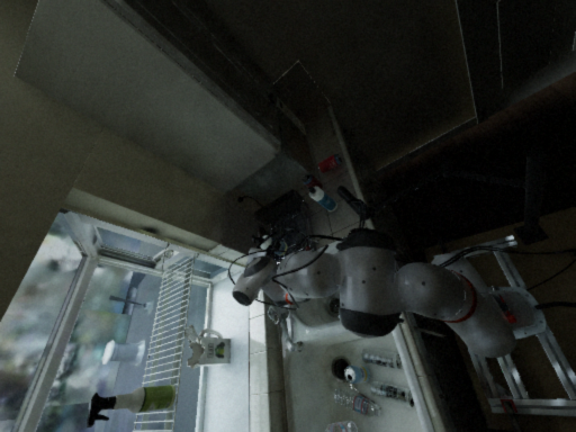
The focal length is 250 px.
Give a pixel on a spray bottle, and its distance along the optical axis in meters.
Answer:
(147, 399), 0.794 meters

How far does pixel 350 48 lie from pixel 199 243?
133.0 cm

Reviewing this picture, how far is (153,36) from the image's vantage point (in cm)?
77.7

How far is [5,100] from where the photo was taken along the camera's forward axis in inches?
29.05

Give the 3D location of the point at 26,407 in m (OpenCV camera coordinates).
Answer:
(-0.828, 0.607, 0.777)

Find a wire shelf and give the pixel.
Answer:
(145,422)

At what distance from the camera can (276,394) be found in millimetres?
1038

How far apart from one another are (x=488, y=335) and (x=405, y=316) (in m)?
0.355

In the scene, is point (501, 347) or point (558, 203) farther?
point (558, 203)

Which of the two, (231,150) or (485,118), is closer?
(231,150)

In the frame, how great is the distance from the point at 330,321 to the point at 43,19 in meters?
1.527

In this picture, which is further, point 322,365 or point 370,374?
point 322,365

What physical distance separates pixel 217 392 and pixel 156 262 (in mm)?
708

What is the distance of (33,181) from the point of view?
706 millimetres

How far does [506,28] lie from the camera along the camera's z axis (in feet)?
4.470

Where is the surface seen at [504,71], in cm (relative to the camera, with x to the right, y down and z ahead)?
(137.8, -92.0, 156.3)

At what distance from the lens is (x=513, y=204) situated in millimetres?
1553

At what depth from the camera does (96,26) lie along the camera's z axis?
27.77 inches

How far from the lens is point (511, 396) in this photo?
2.491ft
